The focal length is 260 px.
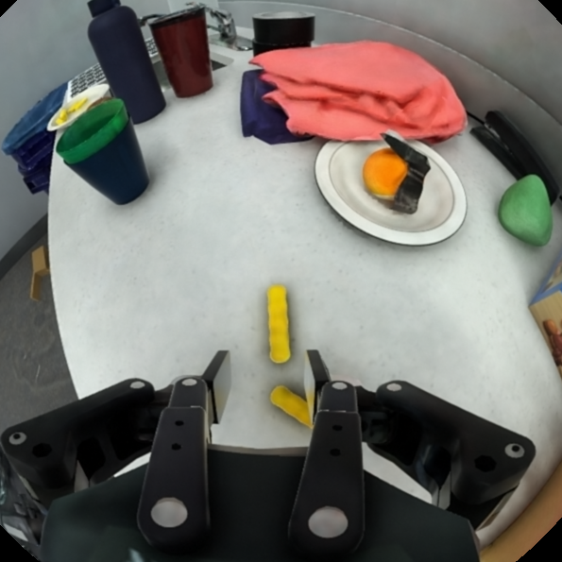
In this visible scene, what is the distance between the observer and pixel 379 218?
21.3 centimetres

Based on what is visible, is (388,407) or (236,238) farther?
(236,238)

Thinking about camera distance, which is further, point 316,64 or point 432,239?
point 316,64

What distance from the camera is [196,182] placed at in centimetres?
24.3

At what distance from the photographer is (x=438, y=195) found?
0.712ft

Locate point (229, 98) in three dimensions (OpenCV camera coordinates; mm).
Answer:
(-77, -271, 314)

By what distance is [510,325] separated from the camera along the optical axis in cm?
16.8

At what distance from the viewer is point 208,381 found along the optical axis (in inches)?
3.59

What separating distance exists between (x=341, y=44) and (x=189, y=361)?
0.511 meters

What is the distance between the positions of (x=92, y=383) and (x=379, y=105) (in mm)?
388

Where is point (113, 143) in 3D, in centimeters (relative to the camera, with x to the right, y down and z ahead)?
(-14.3, -11.7, 16.7)

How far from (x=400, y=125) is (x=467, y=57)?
248 mm

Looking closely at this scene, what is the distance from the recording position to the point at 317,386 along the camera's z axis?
9.1 centimetres

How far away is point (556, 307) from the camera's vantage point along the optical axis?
0.448 feet

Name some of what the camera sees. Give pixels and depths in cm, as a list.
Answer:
- orange fruit (406, 181): 18.3 cm
- dark blue bottle (108, 35): 16.3 cm
- yellow toy fry (278, 347): 16.6 cm

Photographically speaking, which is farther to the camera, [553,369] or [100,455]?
[553,369]

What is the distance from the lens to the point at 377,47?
0.258m

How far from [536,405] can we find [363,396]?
0.227m
